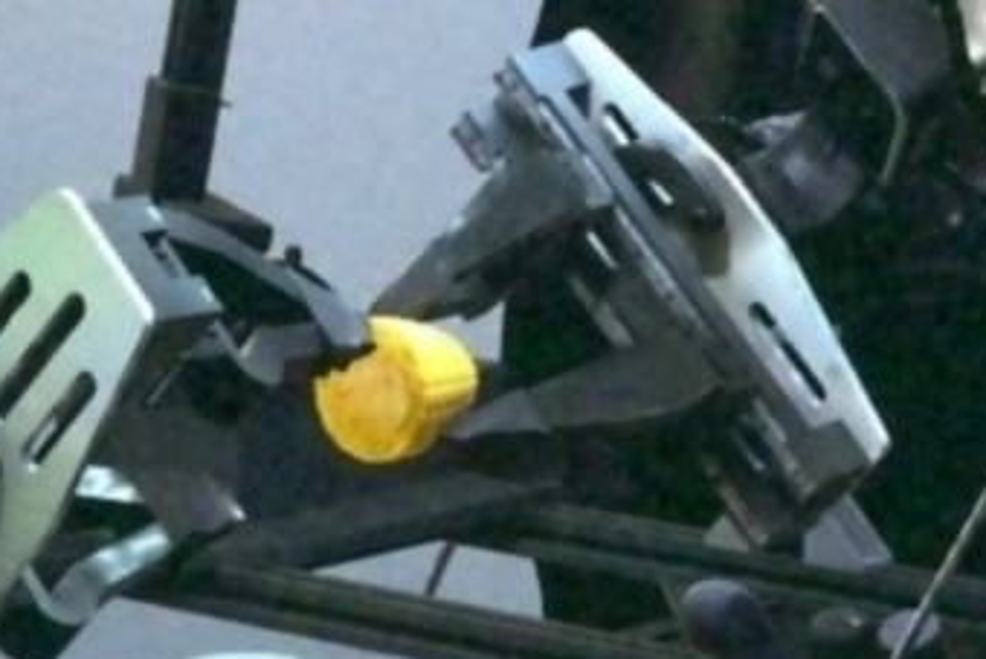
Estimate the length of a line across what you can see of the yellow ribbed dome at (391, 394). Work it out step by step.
True span ≈ 4.1 cm
Edge pixels: (339, 447), (449, 337)
Span in pixels = sqrt((449 - 339)^2 + (447 - 337)^2) = 156 px
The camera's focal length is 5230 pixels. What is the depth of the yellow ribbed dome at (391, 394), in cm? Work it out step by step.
Depth = focal length * true span / span in pixels = 5230 * 4.1 / 156 = 137.5 cm
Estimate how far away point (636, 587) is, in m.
2.128
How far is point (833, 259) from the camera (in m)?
1.462
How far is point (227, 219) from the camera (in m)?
1.986
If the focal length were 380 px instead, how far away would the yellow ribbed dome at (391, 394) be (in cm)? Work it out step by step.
Depth = focal length * true span / span in pixels = 380 * 4.1 / 156 = 10.0 cm
